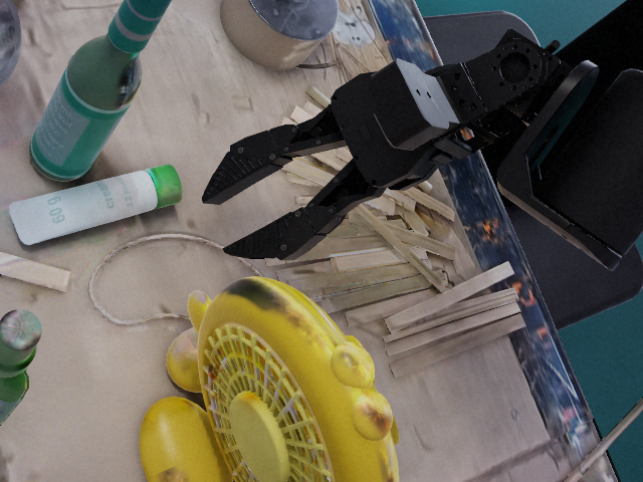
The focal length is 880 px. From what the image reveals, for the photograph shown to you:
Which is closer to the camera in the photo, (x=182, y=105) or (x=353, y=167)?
(x=353, y=167)

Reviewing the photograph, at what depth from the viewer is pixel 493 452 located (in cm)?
81.7

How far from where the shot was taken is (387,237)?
836mm

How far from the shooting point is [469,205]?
918mm

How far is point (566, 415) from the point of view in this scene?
87.9 cm

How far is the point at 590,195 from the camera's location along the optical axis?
57.8cm

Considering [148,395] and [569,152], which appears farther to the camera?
[148,395]

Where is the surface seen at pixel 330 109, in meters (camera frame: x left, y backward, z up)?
(-0.006, -0.657, 0.098)

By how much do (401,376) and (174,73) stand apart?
34.0 cm

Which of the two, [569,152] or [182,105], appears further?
[182,105]

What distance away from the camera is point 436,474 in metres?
0.78

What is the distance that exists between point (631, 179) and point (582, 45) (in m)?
0.69

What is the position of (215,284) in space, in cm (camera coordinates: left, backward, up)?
(8.8, -73.5, -3.6)

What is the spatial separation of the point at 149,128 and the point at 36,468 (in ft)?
0.98

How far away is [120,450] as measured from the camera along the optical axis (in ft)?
2.12

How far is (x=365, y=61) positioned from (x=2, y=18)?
1.270 ft

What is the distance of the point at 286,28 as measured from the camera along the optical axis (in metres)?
0.80
